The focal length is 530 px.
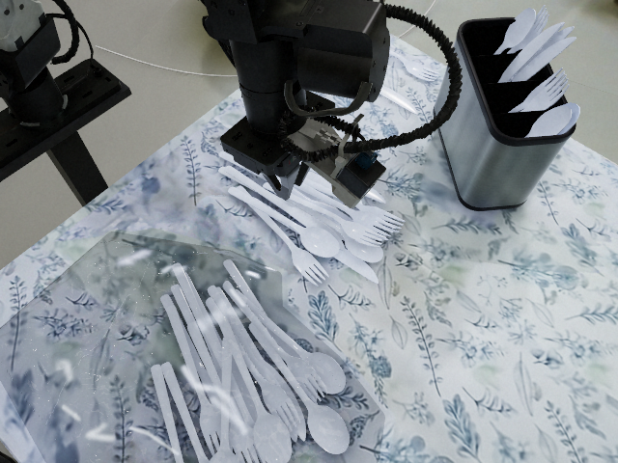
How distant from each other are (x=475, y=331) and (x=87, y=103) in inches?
21.50

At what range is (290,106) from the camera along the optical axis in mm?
435

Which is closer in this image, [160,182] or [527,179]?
[527,179]

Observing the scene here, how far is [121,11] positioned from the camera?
74.40 inches

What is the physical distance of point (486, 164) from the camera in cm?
55.7

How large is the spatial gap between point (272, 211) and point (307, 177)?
0.224 ft

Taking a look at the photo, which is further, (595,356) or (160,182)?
(160,182)

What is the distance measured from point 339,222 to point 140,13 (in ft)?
5.338

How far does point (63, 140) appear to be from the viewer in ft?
2.303

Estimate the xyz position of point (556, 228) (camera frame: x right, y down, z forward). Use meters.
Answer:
(0.289, -0.004, 0.619)

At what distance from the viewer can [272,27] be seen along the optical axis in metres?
0.386

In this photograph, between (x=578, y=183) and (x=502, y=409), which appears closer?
(x=502, y=409)

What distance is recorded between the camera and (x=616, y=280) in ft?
1.925

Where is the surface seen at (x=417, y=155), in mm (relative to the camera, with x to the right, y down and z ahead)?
(137, -96, 668)

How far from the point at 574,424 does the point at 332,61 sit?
41.0 cm

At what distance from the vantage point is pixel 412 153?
26.35 inches

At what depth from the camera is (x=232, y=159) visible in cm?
65.6

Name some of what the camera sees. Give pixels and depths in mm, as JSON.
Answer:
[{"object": "white fork", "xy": [352, 230], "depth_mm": 602}, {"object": "white spoon", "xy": [317, 242], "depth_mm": 599}]
